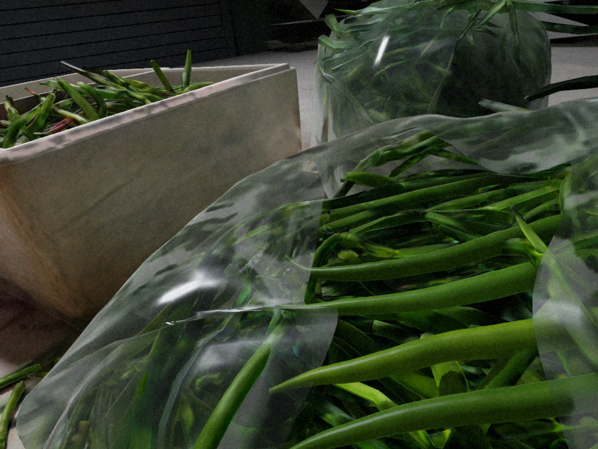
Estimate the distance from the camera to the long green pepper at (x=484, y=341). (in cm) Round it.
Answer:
15
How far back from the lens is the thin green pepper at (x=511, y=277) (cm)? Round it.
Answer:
17
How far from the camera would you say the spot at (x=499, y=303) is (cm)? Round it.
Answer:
25
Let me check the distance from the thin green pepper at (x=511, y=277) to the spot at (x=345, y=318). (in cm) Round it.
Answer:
9
